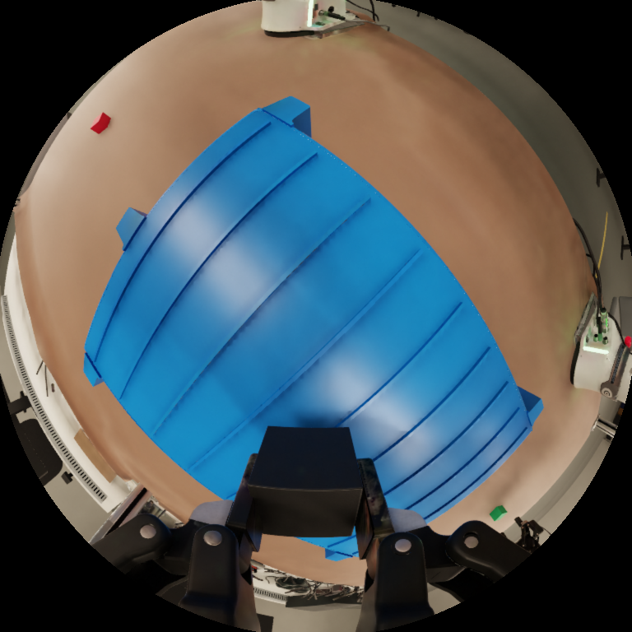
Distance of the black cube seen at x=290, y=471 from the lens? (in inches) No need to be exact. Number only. 2
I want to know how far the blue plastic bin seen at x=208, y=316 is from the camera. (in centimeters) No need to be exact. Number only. 10
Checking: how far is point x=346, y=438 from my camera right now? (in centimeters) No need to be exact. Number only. 8
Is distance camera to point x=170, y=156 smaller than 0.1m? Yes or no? No.
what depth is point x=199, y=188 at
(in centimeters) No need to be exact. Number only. 9
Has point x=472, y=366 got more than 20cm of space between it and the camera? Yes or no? No.
